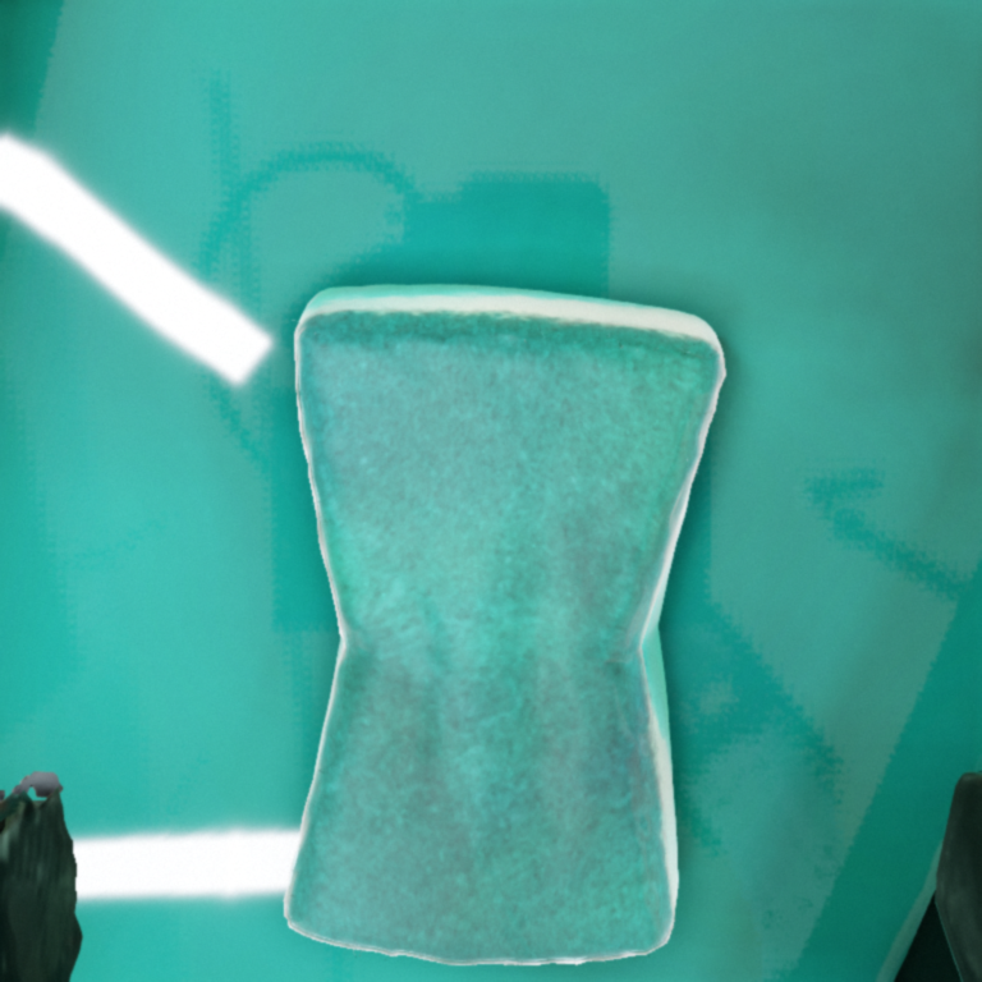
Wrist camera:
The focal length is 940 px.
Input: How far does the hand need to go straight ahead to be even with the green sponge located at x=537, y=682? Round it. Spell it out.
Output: four centimetres
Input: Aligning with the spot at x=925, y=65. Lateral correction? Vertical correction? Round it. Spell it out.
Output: right six centimetres, up seven centimetres
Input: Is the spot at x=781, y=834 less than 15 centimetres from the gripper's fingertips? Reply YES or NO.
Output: YES
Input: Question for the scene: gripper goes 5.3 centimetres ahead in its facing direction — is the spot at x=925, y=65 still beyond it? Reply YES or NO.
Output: YES
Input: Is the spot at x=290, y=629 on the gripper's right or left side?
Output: left
